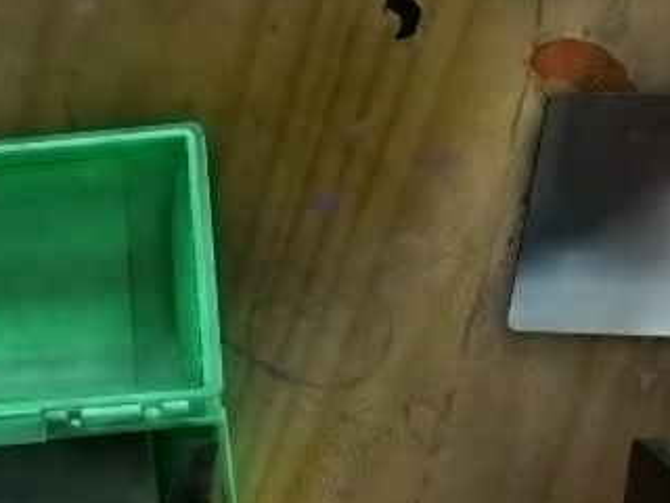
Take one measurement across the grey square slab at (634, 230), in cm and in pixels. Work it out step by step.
True size ~ 7.6 cm
Opposite edges: (615, 335), (660, 94)
Apparent size = sqrt((660 - 615)**2 + (335 - 94)**2) = 245 px
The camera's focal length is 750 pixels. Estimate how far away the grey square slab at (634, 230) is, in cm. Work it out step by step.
Depth = focal length * true size / apparent size = 750 * 7.6 / 245 = 23.3 cm
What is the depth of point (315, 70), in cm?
23.0
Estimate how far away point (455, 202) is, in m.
0.242
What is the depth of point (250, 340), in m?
0.255
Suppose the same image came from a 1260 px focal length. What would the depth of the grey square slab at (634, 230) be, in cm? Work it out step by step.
Depth = focal length * true size / apparent size = 1260 * 7.6 / 245 = 39.1 cm
